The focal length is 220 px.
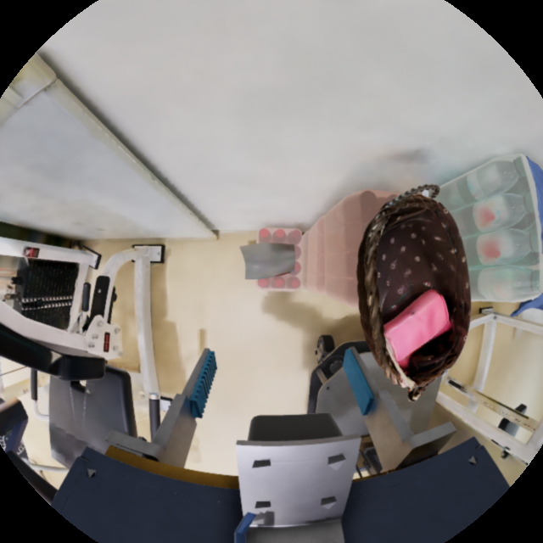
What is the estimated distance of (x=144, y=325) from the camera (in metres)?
0.932

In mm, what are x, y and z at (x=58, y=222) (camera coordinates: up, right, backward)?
(208, -909, -617)

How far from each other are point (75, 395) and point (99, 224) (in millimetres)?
667

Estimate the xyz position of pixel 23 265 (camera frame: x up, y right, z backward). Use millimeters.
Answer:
(24, -1096, -533)

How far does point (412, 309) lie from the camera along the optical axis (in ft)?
1.072

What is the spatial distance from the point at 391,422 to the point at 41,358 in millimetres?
558

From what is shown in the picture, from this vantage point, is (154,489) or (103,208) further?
(103,208)

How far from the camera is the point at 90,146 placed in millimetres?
234

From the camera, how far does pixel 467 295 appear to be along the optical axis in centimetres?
27.6

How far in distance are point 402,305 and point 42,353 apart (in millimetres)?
728

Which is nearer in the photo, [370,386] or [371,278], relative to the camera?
[370,386]

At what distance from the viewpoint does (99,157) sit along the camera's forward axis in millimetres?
273

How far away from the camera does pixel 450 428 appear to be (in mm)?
56

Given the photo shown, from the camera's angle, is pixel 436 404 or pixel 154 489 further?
pixel 436 404

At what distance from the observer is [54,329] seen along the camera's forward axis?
0.389 metres

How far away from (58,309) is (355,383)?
4.449ft

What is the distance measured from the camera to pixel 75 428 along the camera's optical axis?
402 millimetres
